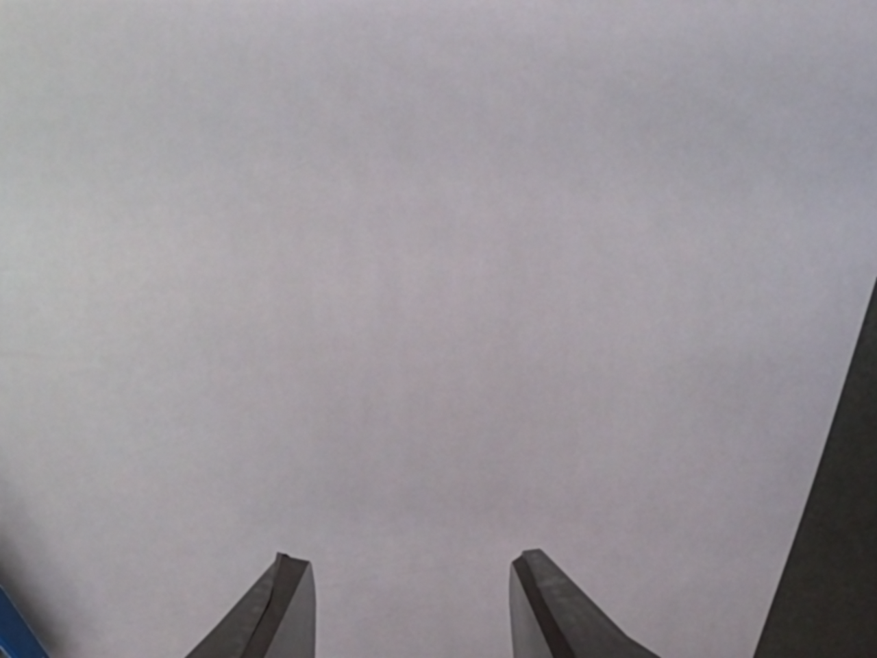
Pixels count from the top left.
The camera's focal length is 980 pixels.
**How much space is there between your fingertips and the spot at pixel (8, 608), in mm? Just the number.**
214

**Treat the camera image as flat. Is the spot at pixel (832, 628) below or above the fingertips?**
below

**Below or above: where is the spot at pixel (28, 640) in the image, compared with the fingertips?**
below

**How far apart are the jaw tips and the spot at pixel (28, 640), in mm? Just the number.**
216

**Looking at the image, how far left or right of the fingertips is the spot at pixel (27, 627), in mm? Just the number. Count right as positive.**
-121

